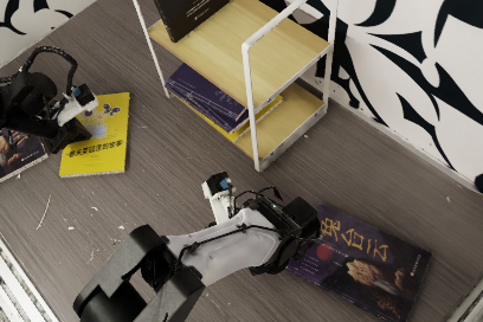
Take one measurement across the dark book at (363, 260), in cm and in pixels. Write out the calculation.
Real span ≈ 14.6 cm
Opposite edges: (343, 300), (379, 229)
Span in the image = √((379 - 343)² + (300 - 229)²) = 80 px
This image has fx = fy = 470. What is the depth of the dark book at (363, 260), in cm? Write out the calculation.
Distance from the camera = focal length · real span / span in the image = 470 · 14.6 / 80 = 85.8 cm
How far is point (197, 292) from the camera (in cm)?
45.2
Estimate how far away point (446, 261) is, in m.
0.83
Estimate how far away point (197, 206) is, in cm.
94.9
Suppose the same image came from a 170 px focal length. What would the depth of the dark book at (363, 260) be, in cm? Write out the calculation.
Distance from the camera = focal length · real span / span in the image = 170 · 14.6 / 80 = 31.0 cm
